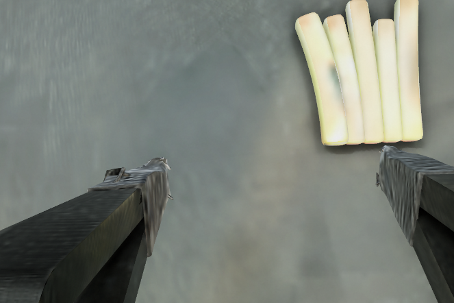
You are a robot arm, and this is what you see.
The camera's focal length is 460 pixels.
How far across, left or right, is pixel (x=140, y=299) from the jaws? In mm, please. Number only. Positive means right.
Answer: -53
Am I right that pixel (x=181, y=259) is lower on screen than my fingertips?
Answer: Yes
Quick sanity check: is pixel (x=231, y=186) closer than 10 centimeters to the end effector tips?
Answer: Yes
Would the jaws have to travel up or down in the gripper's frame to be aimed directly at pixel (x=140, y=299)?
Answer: down
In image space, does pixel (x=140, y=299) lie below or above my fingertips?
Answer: Below
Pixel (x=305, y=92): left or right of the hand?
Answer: right
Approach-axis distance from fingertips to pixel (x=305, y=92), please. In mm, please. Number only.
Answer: 65
